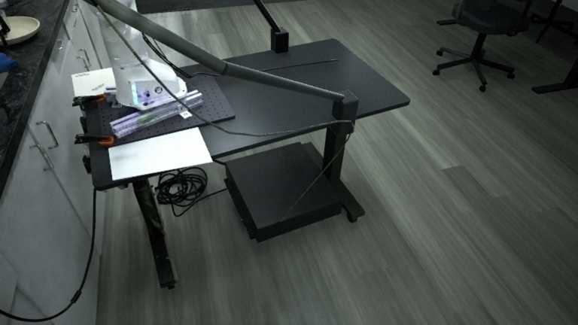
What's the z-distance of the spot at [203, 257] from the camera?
1.71 metres.
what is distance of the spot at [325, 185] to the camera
1.78 metres.
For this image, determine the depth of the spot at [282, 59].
1.60 metres.
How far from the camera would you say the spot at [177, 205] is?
1.92 metres.
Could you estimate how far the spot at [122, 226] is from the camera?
1.83 metres.
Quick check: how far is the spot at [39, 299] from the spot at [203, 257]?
0.76 metres.
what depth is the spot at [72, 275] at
1.27 metres.
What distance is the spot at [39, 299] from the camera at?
1.01 metres.
